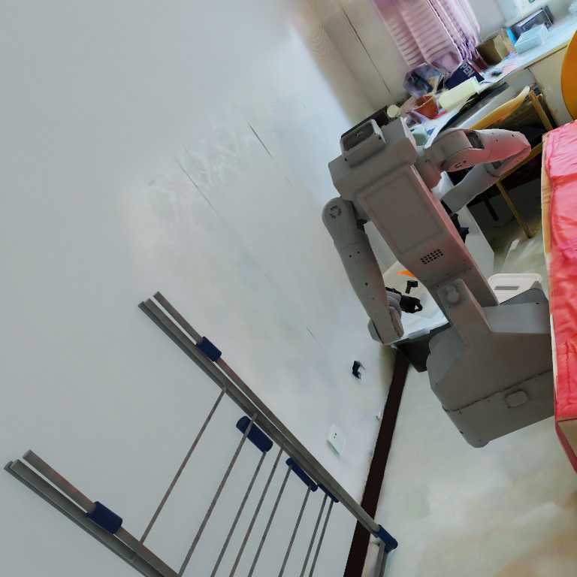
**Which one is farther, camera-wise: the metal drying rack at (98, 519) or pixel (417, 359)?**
pixel (417, 359)

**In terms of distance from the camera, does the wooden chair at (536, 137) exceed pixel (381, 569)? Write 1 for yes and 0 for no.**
1

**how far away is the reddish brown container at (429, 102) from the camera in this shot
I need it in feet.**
9.8 ft

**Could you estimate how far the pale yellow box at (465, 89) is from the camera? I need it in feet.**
9.6 ft

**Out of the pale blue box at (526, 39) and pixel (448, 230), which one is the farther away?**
the pale blue box at (526, 39)

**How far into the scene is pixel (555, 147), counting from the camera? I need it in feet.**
8.4 ft

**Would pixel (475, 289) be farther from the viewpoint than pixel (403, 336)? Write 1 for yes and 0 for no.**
0

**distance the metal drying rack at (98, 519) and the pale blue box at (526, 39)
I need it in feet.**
9.7 ft

